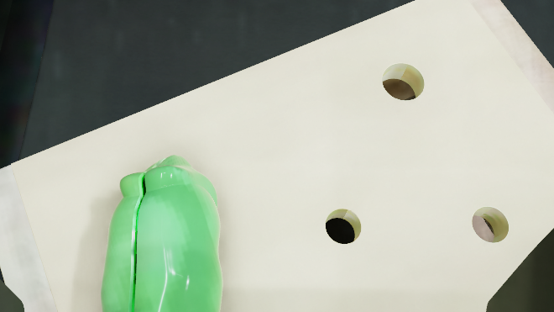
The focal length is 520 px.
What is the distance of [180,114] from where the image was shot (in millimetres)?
186

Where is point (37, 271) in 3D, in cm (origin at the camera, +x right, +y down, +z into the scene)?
(-7.5, 3.6, 16.5)

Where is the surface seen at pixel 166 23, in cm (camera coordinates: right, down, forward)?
(-7.4, -8.9, 35.0)

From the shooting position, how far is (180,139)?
18.3 centimetres

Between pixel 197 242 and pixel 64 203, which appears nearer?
pixel 197 242

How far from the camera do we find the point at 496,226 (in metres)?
0.185

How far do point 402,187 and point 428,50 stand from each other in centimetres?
5.7

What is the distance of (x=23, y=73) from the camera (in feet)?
1.091

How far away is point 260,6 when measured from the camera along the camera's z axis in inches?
14.08

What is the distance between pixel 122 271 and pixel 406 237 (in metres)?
0.090

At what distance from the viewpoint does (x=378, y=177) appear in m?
0.181

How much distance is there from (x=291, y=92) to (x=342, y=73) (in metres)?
0.021

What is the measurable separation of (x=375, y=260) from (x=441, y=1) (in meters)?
0.108

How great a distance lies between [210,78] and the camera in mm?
336

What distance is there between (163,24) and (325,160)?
211 millimetres

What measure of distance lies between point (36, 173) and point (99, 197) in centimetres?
2.3

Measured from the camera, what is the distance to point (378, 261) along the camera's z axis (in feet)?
0.559

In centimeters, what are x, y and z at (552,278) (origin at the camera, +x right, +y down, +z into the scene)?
(3.4, 1.5, 6.6)

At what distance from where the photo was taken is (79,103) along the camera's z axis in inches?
12.80
